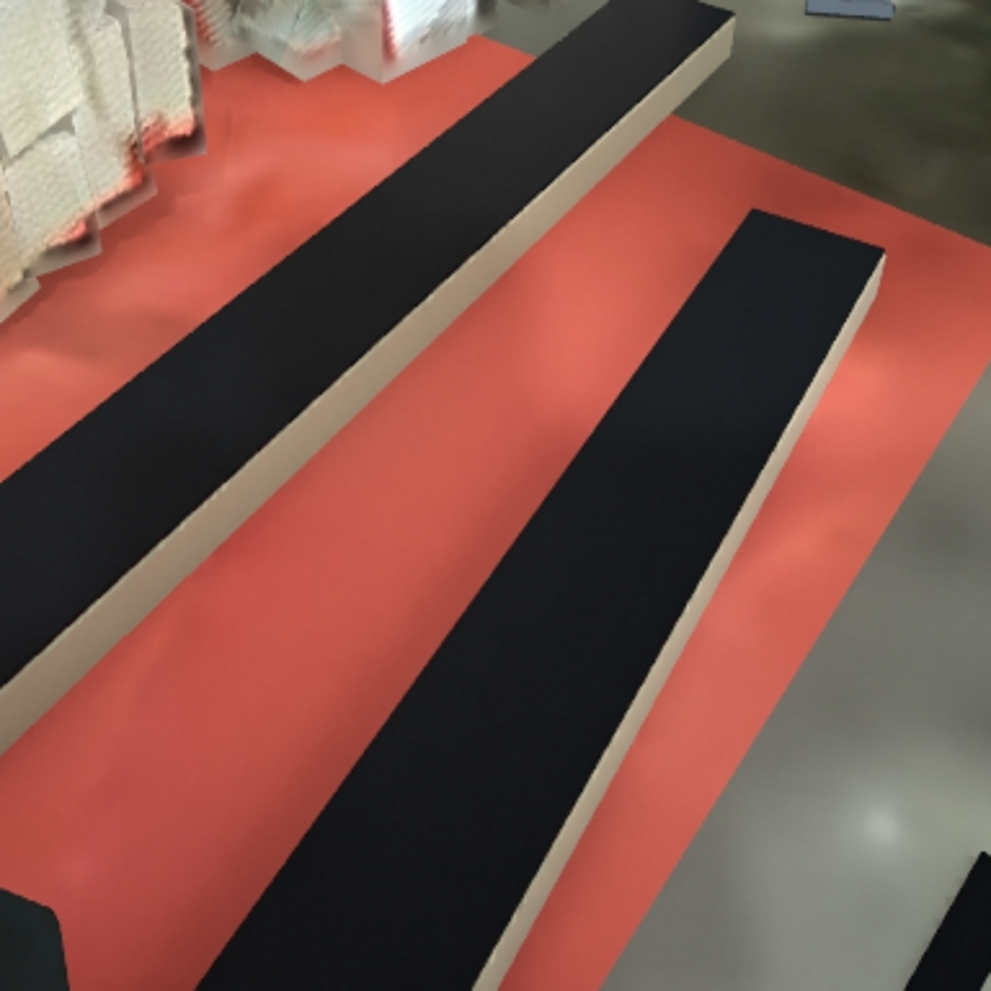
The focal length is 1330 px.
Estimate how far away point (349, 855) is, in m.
0.23
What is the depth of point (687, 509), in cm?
28.7
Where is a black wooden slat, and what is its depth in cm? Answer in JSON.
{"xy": [393, 850], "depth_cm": 22.7}
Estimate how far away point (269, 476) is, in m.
0.30
